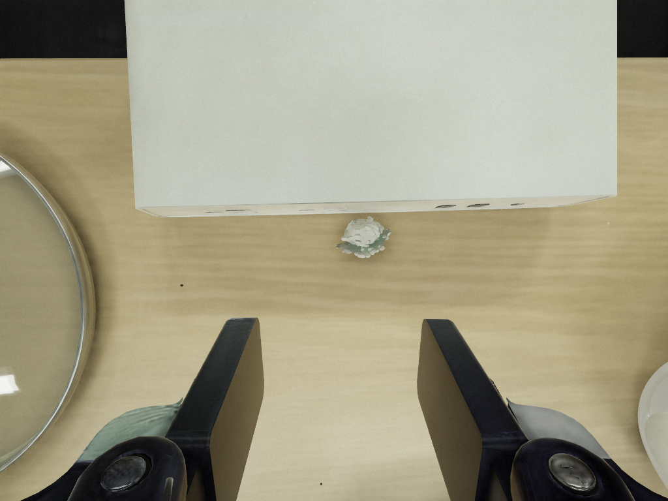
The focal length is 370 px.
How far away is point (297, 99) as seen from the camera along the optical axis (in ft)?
0.396

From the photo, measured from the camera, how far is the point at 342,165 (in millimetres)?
122

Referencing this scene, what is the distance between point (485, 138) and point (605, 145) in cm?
4.2

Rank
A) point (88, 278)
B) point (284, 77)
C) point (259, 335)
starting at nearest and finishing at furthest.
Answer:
1. point (259, 335)
2. point (284, 77)
3. point (88, 278)

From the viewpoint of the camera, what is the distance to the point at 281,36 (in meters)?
0.120

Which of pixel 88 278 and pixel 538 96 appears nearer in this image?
pixel 538 96

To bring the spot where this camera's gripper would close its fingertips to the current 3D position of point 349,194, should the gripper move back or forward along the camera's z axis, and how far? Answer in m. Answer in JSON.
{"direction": "forward", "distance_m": 0.032}

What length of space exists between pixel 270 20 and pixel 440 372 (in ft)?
0.383

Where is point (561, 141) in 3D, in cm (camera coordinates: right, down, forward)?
(7.7, -3.7, 12.5)

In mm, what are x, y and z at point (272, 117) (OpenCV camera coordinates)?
(-20, -44, 121)

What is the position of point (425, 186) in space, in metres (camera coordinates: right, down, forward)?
(0.031, -0.021, 0.123)

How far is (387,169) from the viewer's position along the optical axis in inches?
4.83

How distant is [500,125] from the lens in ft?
0.405

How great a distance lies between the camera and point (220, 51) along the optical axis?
0.392 ft

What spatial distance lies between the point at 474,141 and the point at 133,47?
0.116 metres

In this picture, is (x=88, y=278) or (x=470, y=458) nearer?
(x=470, y=458)

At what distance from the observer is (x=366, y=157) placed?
12.2cm

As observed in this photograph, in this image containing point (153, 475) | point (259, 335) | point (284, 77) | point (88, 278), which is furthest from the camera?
point (88, 278)

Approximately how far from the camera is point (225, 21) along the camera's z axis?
4.69 inches

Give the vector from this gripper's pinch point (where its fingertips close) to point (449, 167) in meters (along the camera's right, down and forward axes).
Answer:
(0.037, -0.052, 0.033)

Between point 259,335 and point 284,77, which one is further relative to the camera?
point 284,77

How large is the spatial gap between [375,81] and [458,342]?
8.9 cm

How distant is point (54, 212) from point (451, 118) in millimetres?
167

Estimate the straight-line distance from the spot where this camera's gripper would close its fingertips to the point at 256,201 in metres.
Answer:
0.058

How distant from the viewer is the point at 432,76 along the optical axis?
122 mm

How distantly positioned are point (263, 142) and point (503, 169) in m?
0.081

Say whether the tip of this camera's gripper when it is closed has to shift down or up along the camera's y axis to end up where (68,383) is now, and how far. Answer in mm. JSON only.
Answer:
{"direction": "down", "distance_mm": 34}
